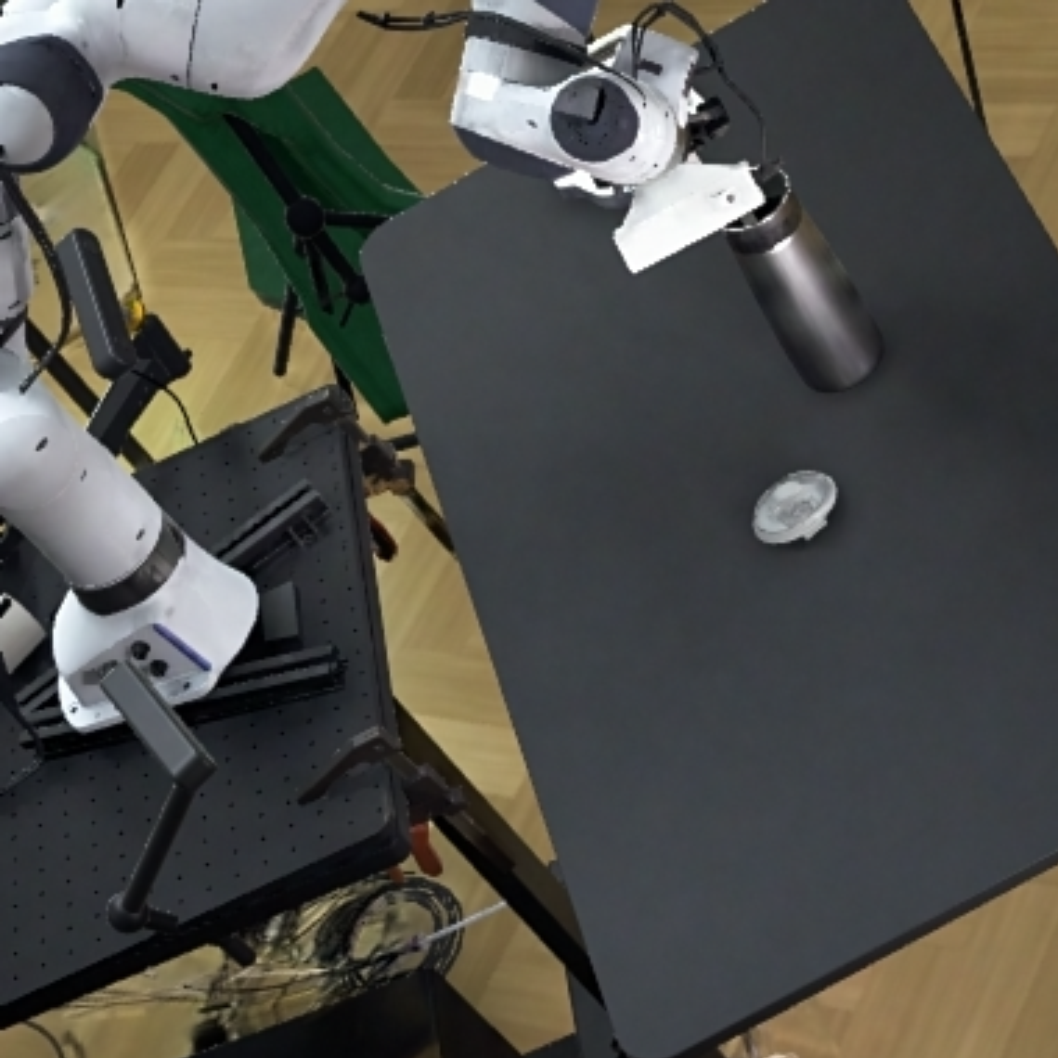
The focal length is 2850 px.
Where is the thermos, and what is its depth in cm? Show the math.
Pixel: (817, 293)
Opposite edges: (763, 310), (840, 264)
Size in pixels = sqrt((840 - 763)^2 + (310 - 264)^2) = 90 px
Actual size: about 8.7 cm
Depth = focal length * actual size / size in pixels = 2850 * 8.7 / 90 = 275.5 cm
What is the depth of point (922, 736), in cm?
256.1
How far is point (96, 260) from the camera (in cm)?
290.9
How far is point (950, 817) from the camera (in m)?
2.50
